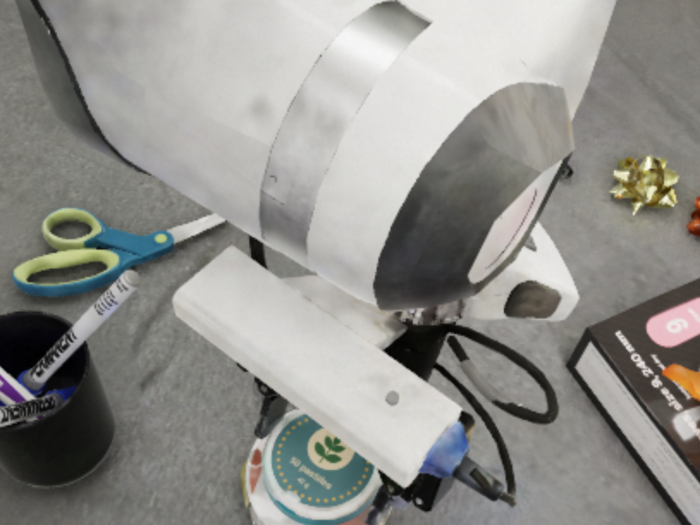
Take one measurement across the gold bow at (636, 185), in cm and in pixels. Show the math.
Actual size ≈ 5.2 cm
Opposite edges: (616, 185), (672, 185)
Apparent size = 672 - 616 = 56 px
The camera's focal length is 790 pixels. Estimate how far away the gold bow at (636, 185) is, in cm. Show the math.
Depth = focal length · actual size / apparent size = 790 · 5.2 / 56 = 73.4 cm
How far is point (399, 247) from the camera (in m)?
0.24
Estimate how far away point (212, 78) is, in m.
0.24
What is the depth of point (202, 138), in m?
0.25
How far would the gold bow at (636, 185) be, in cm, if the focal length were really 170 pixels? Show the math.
Depth = focal length · actual size / apparent size = 170 · 5.2 / 56 = 15.8 cm
